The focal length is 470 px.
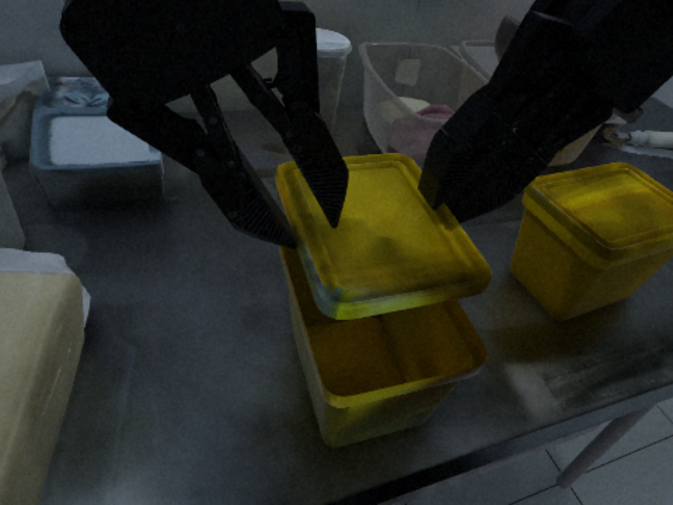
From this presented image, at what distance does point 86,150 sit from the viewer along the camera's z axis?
523 mm

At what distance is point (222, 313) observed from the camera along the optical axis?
1.445 feet

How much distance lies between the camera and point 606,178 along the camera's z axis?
0.48m

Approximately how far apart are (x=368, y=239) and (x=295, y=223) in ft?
0.16

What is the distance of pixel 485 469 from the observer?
97.9 cm

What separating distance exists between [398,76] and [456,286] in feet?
1.83

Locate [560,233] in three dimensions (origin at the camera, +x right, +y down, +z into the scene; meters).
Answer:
(0.206, -0.017, 0.420)

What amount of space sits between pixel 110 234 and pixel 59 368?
214 mm

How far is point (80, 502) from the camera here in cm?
31.6

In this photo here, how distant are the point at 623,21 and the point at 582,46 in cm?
2.5

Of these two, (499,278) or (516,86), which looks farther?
(499,278)

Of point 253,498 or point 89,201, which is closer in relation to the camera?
point 253,498

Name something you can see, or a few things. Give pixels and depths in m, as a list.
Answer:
- white handled pastry wheel [613,139]: 0.777 m

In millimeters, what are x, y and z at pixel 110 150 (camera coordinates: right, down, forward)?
(-243, -110, 528)

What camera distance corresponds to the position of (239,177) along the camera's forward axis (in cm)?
26.0

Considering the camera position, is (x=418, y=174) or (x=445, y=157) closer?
(x=445, y=157)

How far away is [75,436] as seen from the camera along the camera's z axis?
34.7cm

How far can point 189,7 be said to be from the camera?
187 mm
